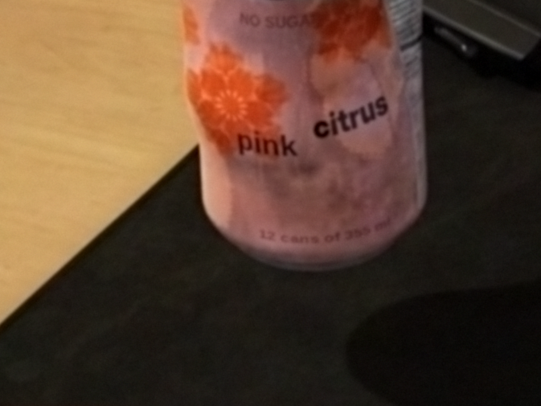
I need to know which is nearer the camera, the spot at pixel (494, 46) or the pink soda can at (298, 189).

The pink soda can at (298, 189).

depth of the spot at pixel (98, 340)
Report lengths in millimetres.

1048mm.

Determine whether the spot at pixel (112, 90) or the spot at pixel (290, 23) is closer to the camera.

The spot at pixel (290, 23).

